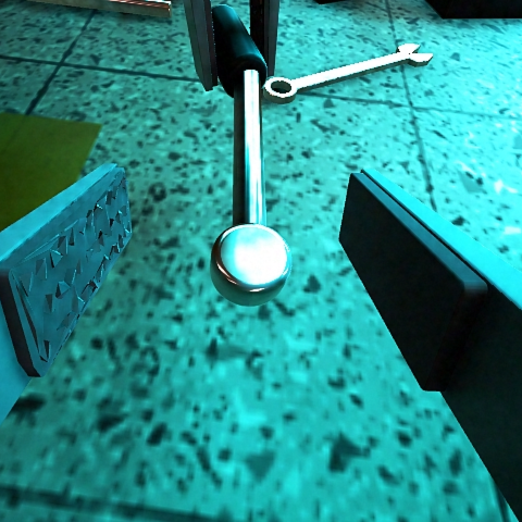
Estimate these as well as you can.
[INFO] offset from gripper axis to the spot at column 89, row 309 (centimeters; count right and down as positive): (-8.0, +8.4)
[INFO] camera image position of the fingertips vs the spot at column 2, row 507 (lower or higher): higher
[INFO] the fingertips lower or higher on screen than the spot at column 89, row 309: higher
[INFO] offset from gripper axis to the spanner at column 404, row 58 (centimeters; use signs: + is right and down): (+15.2, -3.8)
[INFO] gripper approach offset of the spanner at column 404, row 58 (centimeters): 29.6
